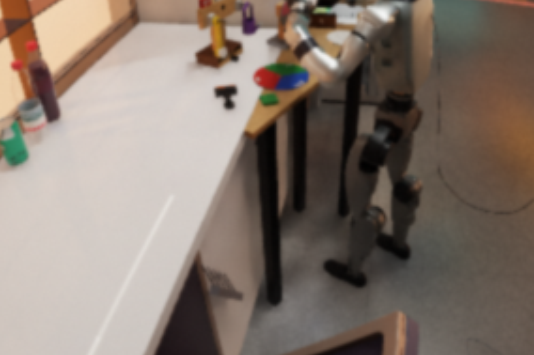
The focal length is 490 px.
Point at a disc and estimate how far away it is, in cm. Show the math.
Pixel: (277, 72)
Edges: (253, 77), (308, 77)
Span in pixels = 308 - 253 = 55 px
Actual span ≈ 15.9 cm
Depth = focal length × actual span / span in pixels = 490 × 15.9 / 55 = 141.7 cm
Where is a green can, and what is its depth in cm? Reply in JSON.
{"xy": [10, 126], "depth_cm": 103.7}
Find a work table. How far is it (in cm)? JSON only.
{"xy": [267, 186], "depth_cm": 140.5}
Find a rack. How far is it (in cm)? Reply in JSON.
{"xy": [230, 8], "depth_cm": 147.0}
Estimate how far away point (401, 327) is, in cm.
96.4
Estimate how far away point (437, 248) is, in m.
1.977
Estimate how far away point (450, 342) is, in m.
1.596
